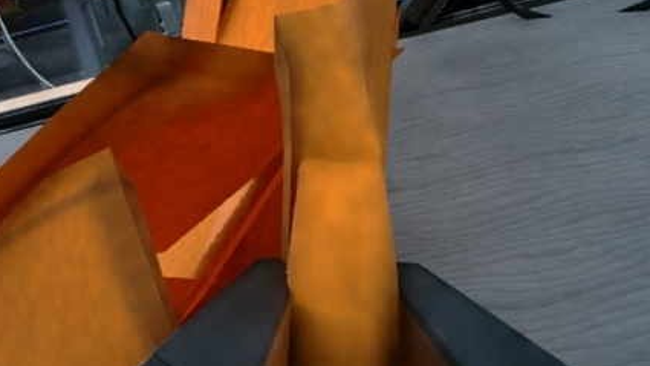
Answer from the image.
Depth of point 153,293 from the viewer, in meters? 0.104
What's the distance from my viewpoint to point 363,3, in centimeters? 13.8
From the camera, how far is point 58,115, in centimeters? 10.6
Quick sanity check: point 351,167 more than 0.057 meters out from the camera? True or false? true
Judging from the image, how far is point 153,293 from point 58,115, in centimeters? 2.6
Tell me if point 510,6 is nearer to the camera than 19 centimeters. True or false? false
